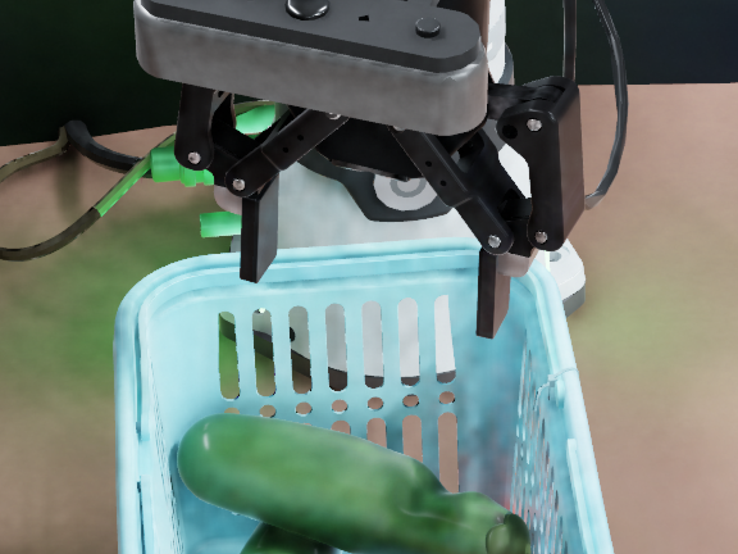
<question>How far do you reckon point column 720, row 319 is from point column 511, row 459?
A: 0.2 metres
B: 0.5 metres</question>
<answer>A</answer>
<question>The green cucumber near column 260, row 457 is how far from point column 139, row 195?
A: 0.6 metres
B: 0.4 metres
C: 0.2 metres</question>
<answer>B</answer>
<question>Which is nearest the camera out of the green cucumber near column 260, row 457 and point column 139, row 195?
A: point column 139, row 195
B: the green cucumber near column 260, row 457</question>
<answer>B</answer>
